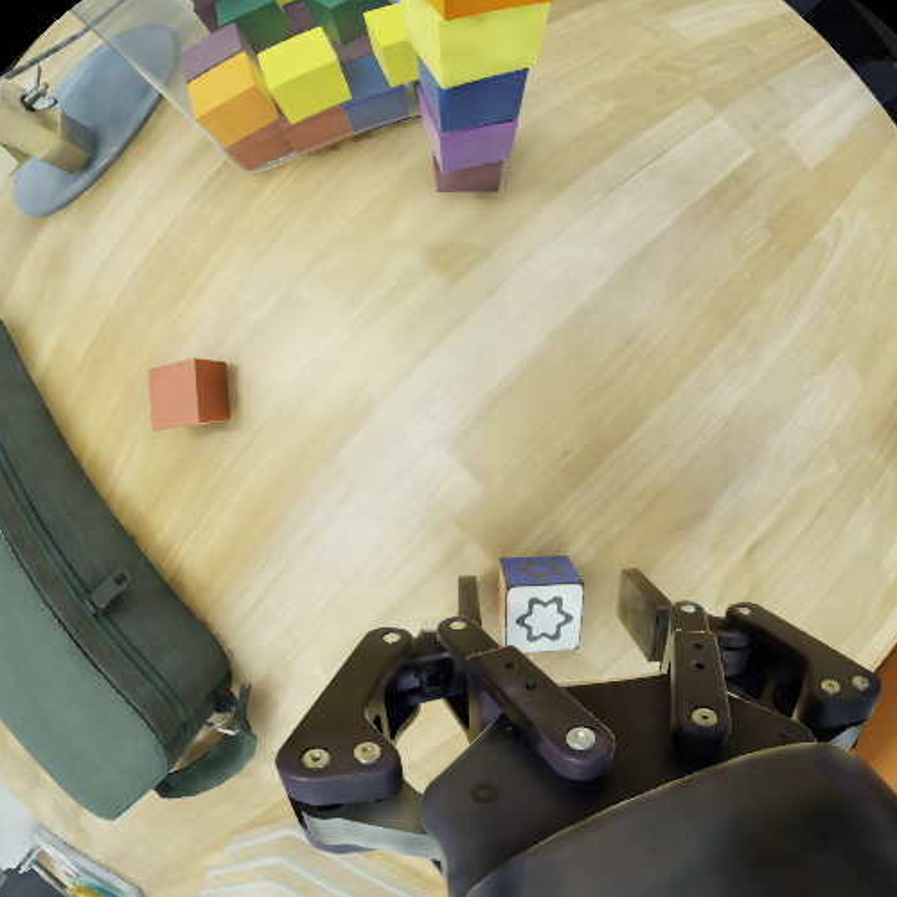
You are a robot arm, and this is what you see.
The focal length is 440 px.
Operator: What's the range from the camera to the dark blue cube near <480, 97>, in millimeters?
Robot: ~83 millimeters.
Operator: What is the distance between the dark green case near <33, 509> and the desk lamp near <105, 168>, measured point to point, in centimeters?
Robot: ~18.7 centimeters.
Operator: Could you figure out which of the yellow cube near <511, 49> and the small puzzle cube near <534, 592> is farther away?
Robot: The small puzzle cube.
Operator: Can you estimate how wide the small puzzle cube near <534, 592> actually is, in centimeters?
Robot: ~3.1 centimeters.
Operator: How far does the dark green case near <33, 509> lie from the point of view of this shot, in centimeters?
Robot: ~12.5 centimeters.
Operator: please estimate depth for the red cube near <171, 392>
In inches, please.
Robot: ~5.5 inches.
